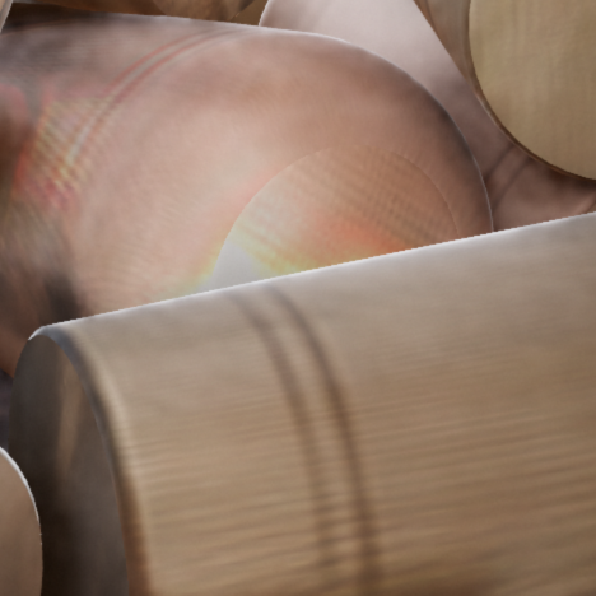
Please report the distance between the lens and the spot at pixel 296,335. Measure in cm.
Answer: About 32.7 cm.
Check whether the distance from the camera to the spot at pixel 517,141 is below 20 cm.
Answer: No.
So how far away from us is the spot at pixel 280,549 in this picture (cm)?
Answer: About 31.5 cm.
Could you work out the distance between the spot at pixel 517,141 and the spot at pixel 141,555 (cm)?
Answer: About 10.1 cm.
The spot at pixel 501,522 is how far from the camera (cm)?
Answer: About 32.2 cm.
